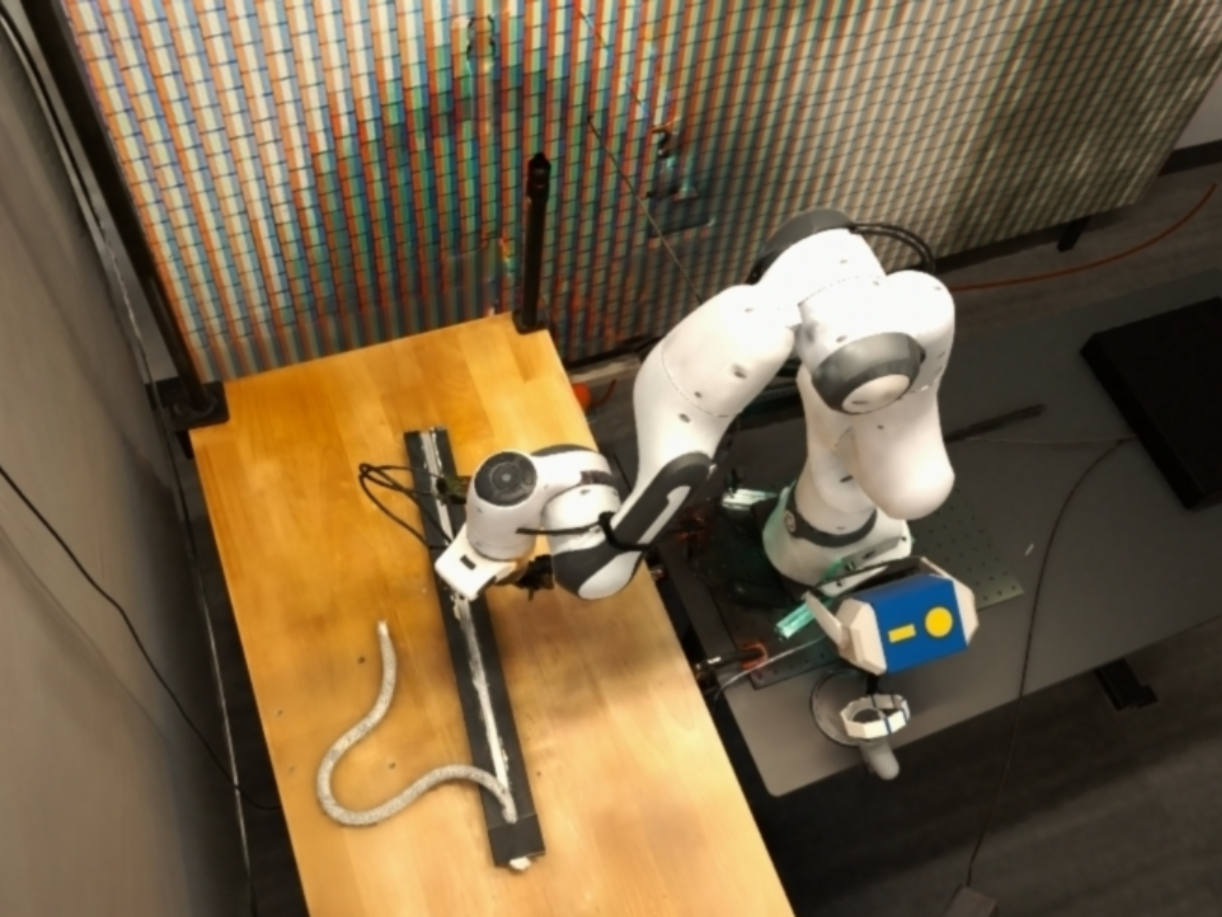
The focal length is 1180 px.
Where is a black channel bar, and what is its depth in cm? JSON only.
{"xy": [491, 719], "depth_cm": 166.1}
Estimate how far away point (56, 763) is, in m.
1.16
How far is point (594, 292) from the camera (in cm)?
248.3
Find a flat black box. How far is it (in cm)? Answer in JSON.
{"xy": [1213, 387], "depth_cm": 196.5}
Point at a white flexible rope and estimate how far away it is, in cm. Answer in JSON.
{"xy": [487, 781], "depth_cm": 158.9}
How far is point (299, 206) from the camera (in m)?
1.98
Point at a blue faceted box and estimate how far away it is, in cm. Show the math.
Position in the image: (896, 636)
Edge pixels: (828, 635), (969, 590)
Apparent size = √((969 - 828)² + (635 - 590)²) = 148 px
Physical size ≈ 19.6 cm
Distance = focal length × physical size / apparent size = 1180 × 19.6 / 148 = 156.3 cm
